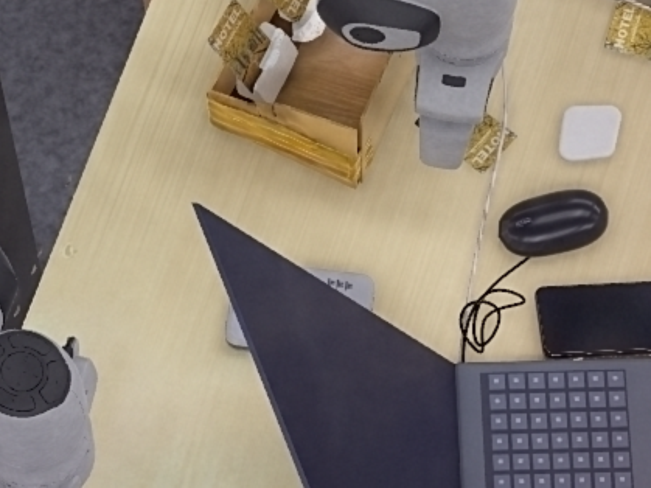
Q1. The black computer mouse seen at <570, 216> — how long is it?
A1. 0.11 metres

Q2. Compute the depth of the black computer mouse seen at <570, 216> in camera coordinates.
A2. 3.13 metres

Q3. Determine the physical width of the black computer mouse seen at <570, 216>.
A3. 0.06 metres

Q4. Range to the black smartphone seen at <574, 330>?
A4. 3.10 metres

